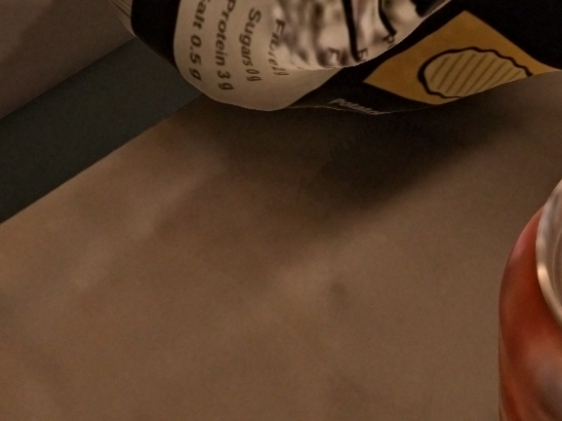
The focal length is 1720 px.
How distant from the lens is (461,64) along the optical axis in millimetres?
445

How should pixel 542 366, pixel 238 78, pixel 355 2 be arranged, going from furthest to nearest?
pixel 238 78 > pixel 355 2 > pixel 542 366

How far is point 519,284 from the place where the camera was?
11.83 inches

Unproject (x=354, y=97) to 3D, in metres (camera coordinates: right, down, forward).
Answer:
(0.019, -0.030, 0.452)

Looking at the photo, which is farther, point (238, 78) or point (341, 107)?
point (341, 107)

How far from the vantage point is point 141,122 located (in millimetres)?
775

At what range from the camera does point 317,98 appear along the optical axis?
0.447m

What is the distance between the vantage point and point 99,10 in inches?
30.67

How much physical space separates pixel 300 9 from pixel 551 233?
0.387 ft

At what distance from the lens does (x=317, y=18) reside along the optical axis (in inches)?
15.46

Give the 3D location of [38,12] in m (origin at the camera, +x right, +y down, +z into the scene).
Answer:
(-0.106, -0.087, 0.754)

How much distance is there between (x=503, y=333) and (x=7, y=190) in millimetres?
482

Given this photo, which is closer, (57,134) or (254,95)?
(254,95)

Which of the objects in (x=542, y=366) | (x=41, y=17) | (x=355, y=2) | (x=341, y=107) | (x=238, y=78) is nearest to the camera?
(x=542, y=366)

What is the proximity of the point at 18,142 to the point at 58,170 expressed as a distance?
0.025 metres

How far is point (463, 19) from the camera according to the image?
1.399 ft

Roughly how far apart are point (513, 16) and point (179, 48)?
3.28 inches

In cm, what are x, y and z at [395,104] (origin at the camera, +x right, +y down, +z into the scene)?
(3.1, -2.8, 45.9)

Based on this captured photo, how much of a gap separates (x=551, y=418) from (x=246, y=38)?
15.0 centimetres

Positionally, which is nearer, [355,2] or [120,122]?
[355,2]

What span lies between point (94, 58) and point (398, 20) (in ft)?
1.439

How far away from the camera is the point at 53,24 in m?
0.765

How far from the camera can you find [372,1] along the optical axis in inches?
15.06
